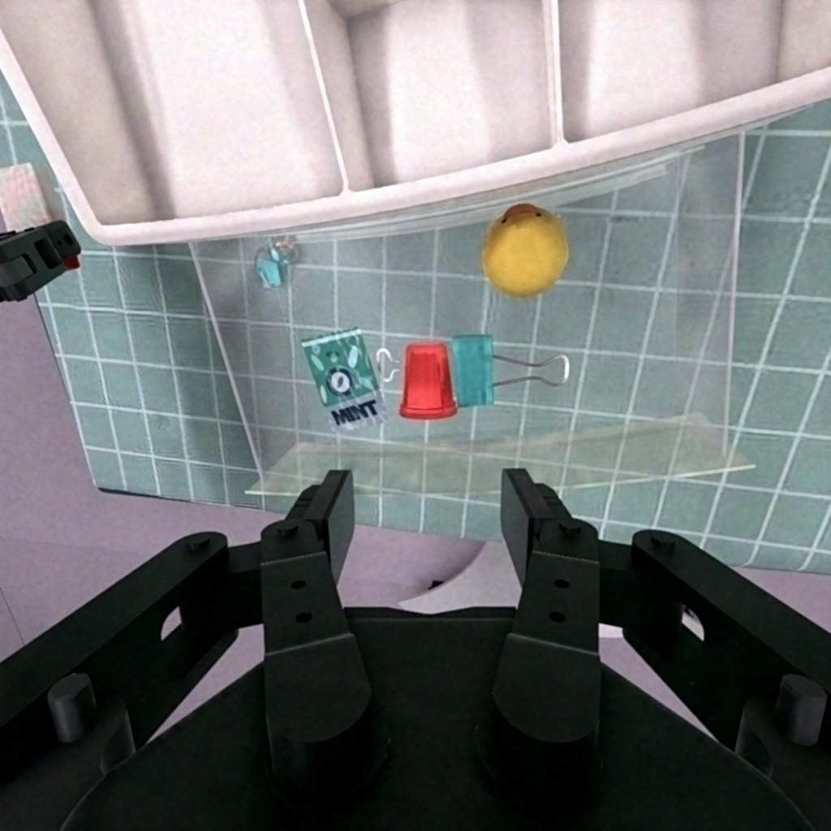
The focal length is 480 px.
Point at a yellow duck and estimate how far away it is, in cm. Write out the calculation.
Pixel: (527, 253)
Endpoints: (503, 292), (547, 210)
Apparent size = sqrt((547 - 503)**2 + (292 - 210)**2) = 93 px
True size ~ 3.8 cm
Distance from the camera = focal length * true size / apparent size = 480 * 3.8 / 93 = 19.6 cm
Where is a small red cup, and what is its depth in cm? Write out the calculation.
Pixel: (424, 394)
Endpoints: (428, 341), (428, 419)
Apparent size = 419 - 341 = 78 px
True size ~ 3.6 cm
Distance from the camera = focal length * true size / apparent size = 480 * 3.6 / 78 = 22.2 cm
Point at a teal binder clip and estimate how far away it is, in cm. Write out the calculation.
Pixel: (471, 358)
Endpoints: (454, 371), (568, 362)
Apparent size = sqrt((568 - 454)**2 + (371 - 362)**2) = 114 px
True size ~ 5.3 cm
Distance from the camera = focal length * true size / apparent size = 480 * 5.3 / 114 = 22.3 cm
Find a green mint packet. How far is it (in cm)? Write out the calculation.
Pixel: (349, 395)
Endpoints: (330, 333), (360, 426)
Apparent size = sqrt((360 - 330)**2 + (426 - 333)**2) = 98 px
True size ~ 5.1 cm
Distance from the camera = focal length * true size / apparent size = 480 * 5.1 / 98 = 25.0 cm
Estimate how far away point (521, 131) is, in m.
0.15
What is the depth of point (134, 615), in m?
0.08
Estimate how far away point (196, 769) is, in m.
0.06
